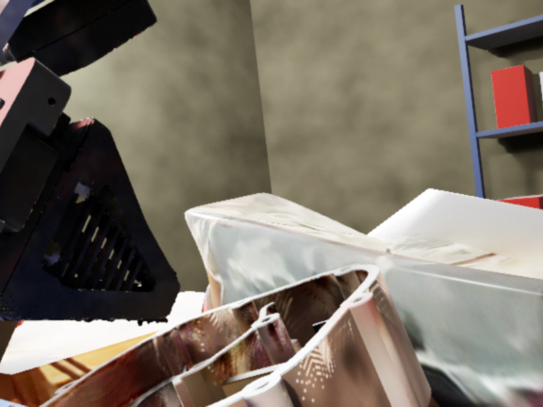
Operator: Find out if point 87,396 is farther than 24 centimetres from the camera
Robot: yes
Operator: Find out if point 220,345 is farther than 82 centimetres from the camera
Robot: no
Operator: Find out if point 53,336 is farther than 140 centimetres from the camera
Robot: no
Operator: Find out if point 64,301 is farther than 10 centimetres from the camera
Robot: yes
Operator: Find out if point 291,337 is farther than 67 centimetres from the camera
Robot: no
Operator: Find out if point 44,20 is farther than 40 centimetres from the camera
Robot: no
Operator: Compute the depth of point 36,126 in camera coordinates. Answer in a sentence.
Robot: Point 36,126 sits about 16.3 centimetres away.
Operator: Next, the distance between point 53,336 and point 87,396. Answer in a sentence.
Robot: I'd say 83.4 centimetres.
